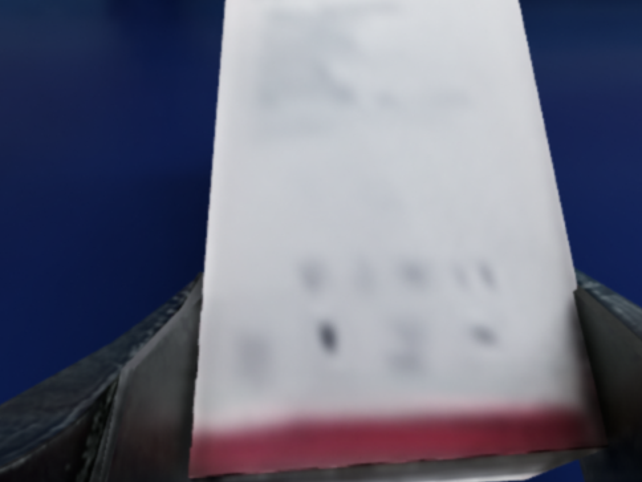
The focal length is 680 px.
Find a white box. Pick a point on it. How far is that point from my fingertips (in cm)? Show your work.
Where the fingertips would meet: at (381, 266), depth ≈ 14.3 cm
White box: at (345, 218), depth ≈ 13.2 cm
Forward = object depth − fingertip depth = 13.2 − 14.3 = -1.1 cm
Right of the fingertips ≈ -0.7 cm
Down from the fingertips ≈ -1.1 cm
Total distance = √(forward² + right² + down²) = √((-1.1)² + (-0.7)² + (-1.1)²) = 1.7 cm
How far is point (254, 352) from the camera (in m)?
0.120
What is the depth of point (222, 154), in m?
0.139
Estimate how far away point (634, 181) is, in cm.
27.6
